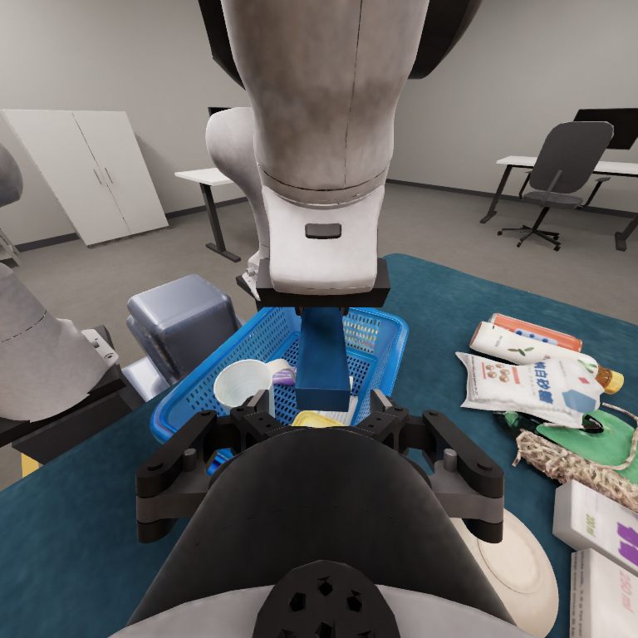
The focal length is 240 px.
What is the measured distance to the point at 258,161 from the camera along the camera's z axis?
0.478ft

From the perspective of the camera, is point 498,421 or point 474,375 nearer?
point 498,421

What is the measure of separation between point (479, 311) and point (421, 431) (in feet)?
2.035

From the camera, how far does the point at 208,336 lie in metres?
0.646

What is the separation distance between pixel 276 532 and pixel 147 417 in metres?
0.485

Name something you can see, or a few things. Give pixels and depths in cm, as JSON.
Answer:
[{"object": "blue box", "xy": [325, 348], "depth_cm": 27.0}, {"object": "white bottle", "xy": [492, 338], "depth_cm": 48.0}, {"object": "white sugar bag", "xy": [542, 390], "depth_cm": 39.6}]

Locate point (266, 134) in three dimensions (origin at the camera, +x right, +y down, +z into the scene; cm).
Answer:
(-2.8, -9.7, 12.8)

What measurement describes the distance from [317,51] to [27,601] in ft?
1.703

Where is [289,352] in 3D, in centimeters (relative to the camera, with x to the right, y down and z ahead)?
(-6.3, 7.1, 51.8)

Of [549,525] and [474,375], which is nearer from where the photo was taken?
[549,525]

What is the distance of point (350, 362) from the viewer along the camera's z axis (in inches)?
19.51

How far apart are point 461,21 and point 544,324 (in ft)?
2.202

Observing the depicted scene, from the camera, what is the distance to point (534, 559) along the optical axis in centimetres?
23.5

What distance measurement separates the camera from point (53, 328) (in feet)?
1.252

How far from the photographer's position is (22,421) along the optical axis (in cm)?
38.1

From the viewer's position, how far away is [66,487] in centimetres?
33.2

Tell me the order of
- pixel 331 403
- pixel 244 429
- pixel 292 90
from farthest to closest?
pixel 331 403 → pixel 244 429 → pixel 292 90

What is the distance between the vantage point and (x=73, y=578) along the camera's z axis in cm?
26.5
